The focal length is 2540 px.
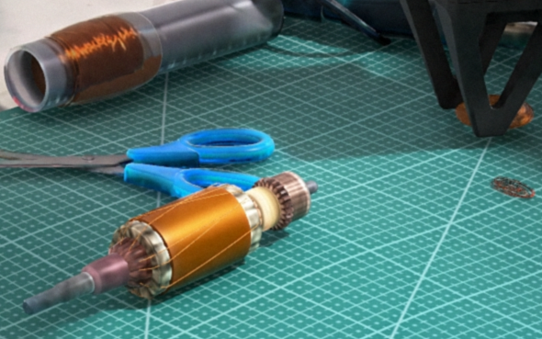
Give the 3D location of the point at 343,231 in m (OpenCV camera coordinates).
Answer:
(0.030, 0.026, 1.055)

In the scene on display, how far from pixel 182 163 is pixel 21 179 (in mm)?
71

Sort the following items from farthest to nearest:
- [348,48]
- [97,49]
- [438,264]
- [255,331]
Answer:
1. [348,48]
2. [97,49]
3. [438,264]
4. [255,331]

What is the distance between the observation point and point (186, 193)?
1071 millimetres

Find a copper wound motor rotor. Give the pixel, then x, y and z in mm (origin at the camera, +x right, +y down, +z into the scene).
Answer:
(178, 229), at (-36, 23, 988)

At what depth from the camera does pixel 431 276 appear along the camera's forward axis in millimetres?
1023

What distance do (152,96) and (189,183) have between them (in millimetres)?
127

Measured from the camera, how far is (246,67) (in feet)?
4.044

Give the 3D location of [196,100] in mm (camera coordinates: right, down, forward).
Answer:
(-35, -32, 1193)

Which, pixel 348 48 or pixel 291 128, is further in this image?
pixel 348 48

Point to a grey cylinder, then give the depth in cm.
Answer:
[64,64], 115.2 cm

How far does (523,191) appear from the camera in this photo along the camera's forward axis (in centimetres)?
111.2

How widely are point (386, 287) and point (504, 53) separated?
0.273 meters

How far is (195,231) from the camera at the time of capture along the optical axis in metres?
0.991

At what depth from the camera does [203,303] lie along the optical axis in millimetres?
993

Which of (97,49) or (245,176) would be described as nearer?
(245,176)

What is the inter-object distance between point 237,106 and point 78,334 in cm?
24.4

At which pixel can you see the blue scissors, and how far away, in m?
(161,165), 1.110 m

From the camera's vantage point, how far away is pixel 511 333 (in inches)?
38.60

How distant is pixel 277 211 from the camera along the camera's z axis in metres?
1.027
